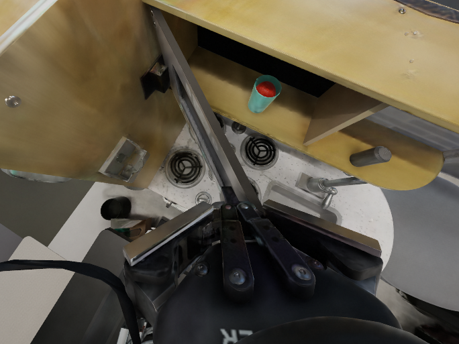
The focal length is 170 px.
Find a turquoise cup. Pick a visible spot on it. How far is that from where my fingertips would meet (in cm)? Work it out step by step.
Where the fingertips would meet: at (226, 195), depth: about 16.5 cm
Turquoise cup: at (255, 107), depth: about 33.2 cm
Ahead = object depth - fingertip depth = 33.2 - 16.5 = 16.7 cm
Right of the fingertips: about 7.7 cm
Down from the fingertips: about -12.6 cm
Total distance = sqrt(ahead^2 + right^2 + down^2) = sqrt(16.7^2 + 7.7^2 + (-12.6)^2) = 22.3 cm
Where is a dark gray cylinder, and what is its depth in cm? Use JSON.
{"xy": [375, 158], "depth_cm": 28.3}
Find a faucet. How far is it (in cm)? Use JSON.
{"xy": [355, 180], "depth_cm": 39.4}
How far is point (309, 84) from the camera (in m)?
0.353
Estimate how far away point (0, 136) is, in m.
0.135
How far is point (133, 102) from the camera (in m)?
0.273
